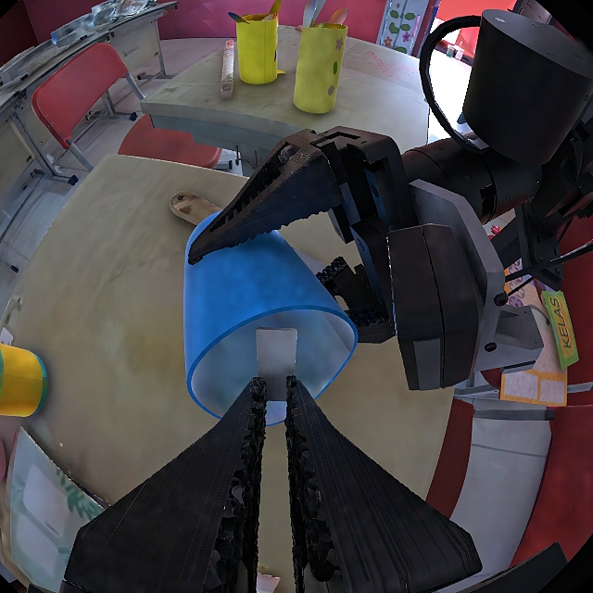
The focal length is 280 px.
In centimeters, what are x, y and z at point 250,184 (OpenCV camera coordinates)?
(-2.3, -5.5, 13.0)

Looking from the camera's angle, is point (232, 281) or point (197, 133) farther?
point (197, 133)

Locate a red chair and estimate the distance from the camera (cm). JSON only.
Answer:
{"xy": [50, 106], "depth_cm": 42.3}

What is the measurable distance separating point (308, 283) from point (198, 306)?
1.58 inches

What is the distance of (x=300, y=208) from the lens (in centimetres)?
10.0

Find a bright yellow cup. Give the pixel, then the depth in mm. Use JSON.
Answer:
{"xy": [254, 59], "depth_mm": 341}

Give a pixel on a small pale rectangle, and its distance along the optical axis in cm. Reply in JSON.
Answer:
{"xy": [278, 364], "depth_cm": 8.8}

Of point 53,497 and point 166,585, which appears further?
point 53,497

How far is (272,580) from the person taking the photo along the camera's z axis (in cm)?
14.3

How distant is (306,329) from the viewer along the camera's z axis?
0.495ft

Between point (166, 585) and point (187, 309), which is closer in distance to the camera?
point (166, 585)

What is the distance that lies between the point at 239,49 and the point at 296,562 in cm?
56.5

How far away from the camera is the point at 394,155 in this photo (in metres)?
0.091

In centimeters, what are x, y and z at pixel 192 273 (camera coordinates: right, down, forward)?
(-4.8, -1.0, 12.1)

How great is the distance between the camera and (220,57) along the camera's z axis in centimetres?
44.4

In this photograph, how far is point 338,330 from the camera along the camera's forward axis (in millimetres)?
123

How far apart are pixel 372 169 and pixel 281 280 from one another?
0.191 feet

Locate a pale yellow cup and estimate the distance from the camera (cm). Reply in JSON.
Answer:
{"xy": [318, 37], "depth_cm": 24.1}

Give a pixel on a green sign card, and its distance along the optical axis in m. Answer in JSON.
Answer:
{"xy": [567, 356], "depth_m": 0.534}

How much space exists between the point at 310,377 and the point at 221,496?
100mm

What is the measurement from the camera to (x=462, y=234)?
77 millimetres

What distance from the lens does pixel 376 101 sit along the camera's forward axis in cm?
39.4
